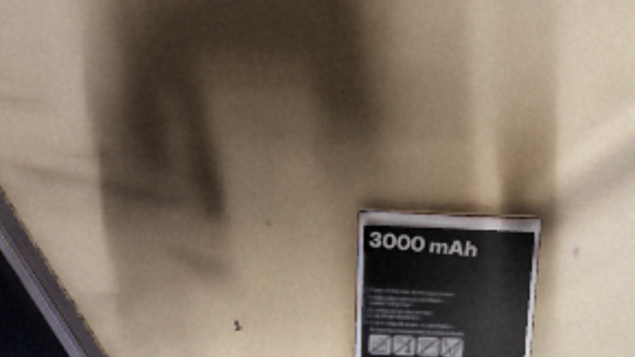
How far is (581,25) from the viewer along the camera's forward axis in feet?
0.503

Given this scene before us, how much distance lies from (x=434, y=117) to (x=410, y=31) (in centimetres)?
2.9

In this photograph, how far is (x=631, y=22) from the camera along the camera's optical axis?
150 millimetres

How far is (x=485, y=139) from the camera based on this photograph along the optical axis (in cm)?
16.3

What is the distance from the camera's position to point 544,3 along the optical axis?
0.156m

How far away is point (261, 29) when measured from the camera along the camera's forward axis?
0.576 feet

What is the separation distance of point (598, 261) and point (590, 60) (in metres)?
0.069

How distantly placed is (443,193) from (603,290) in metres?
0.067

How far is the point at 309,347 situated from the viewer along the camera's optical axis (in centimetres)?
18.1

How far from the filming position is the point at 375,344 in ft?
0.558

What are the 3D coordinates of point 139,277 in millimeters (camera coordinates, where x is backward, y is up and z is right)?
(-192, -36, -60)

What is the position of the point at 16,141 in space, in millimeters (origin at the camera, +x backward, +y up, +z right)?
(-196, 11, -98)

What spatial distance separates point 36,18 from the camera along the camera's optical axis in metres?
0.191

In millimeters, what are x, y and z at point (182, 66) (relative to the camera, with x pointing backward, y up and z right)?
(-182, 36, -41)

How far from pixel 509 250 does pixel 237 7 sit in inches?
4.77

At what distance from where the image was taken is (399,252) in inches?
6.52
